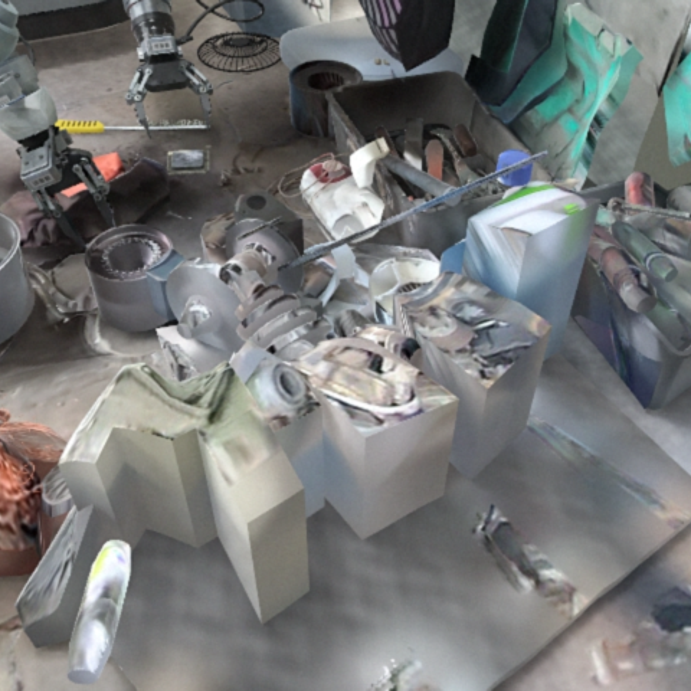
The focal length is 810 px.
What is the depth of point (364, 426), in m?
0.692
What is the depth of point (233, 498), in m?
0.626
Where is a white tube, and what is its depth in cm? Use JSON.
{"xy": [84, 660], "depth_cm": 58.1}
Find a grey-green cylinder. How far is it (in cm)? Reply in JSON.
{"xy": [661, 268], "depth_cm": 91.2}
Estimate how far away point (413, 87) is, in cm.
134.1
